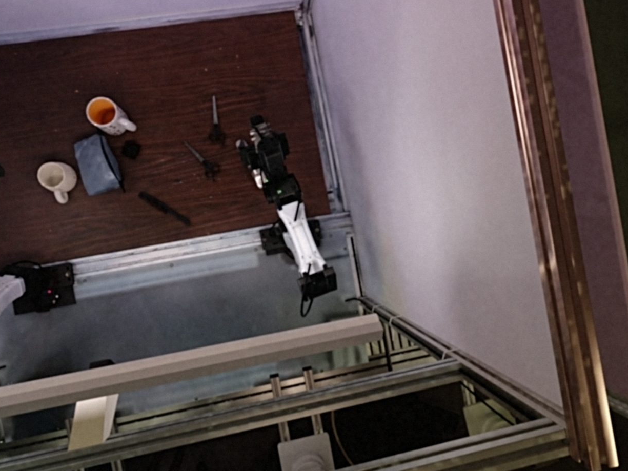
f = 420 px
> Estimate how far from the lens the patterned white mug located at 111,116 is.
The estimated depth of the patterned white mug located at 111,116 from the camera is 1.35 metres.
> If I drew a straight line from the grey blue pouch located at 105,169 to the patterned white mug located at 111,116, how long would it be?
The grey blue pouch located at 105,169 and the patterned white mug located at 111,116 sit about 0.20 metres from each other.
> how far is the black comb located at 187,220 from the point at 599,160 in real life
From the point at 599,160 to the black comb located at 187,220 it is 1.16 metres.
